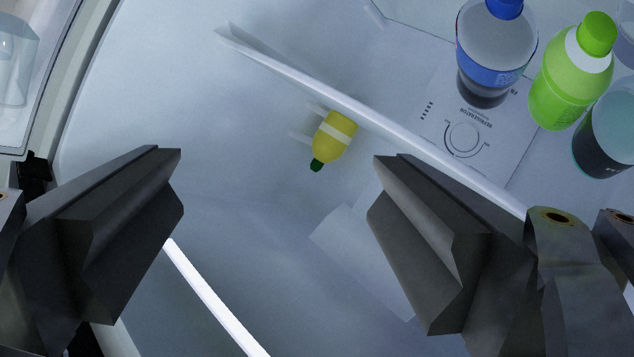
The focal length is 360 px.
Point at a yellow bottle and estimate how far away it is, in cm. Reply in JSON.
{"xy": [333, 146], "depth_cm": 55.3}
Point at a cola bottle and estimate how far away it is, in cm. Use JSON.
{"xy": [478, 41], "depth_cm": 27.2}
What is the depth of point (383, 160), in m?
0.098
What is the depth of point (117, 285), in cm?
6.2
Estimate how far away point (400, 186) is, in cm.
8.0
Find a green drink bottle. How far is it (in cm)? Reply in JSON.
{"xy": [551, 101], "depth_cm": 28.8}
